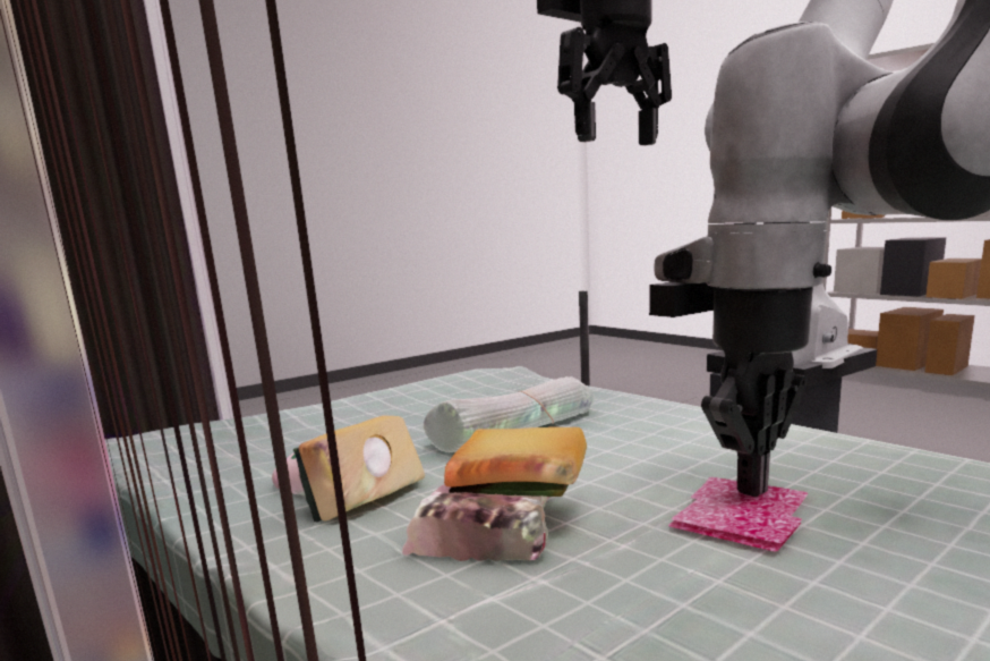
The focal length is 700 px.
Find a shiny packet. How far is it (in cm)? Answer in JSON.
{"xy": [468, 531], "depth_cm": 49.0}
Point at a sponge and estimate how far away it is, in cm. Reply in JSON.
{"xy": [403, 468], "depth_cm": 62.0}
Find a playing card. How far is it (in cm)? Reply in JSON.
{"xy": [728, 522], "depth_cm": 53.2}
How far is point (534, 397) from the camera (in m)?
0.79
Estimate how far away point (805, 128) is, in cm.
47.6
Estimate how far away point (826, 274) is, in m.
0.51
